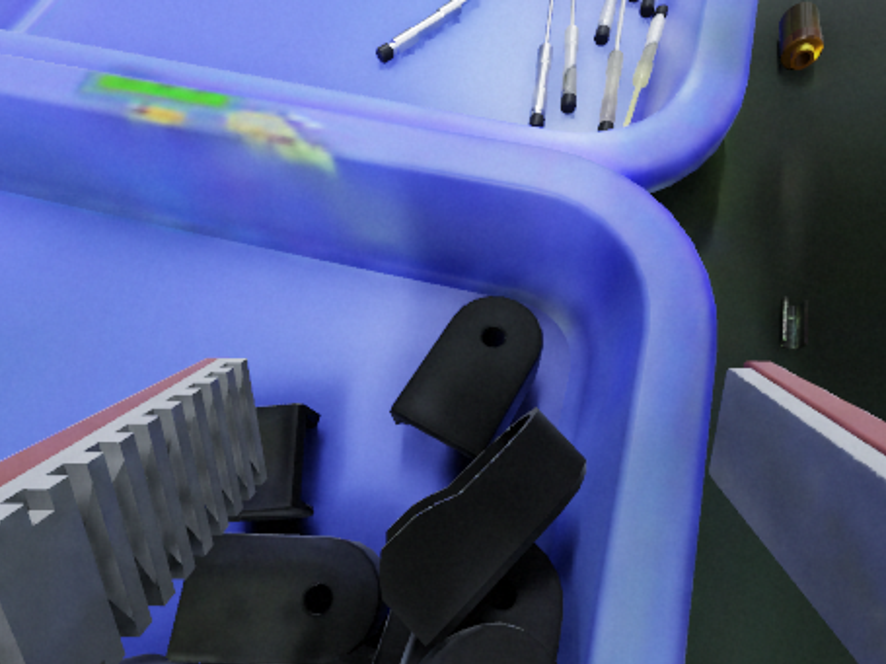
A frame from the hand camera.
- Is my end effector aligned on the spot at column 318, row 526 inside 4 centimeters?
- no
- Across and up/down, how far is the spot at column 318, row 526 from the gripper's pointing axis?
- The in-plane displacement from the gripper axis to the spot at column 318, row 526 amounts to 4.6 centimeters to the left and 5.1 centimeters down.
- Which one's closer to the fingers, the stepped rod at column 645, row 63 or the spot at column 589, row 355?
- Closest is the spot at column 589, row 355.
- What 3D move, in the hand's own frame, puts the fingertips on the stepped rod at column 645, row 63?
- The gripper should go 5.8 centimeters to the right, 8.0 centimeters up and 14.4 centimeters forward.
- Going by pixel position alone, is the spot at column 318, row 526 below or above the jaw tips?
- In the photo, the spot at column 318, row 526 is below the jaw tips.
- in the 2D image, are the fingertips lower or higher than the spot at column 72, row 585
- The fingertips are higher in the 2D image.
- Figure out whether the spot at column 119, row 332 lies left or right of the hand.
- It's left for the spot at column 119, row 332.
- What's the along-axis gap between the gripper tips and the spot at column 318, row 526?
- Roughly 4.2 centimeters ahead of the tips.
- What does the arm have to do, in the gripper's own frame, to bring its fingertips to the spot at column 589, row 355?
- In the end effector's own frame, reaching the spot at column 589, row 355 takes a move of 2.9 centimeters to the right, 1.1 centimeters down and 6.8 centimeters forward.
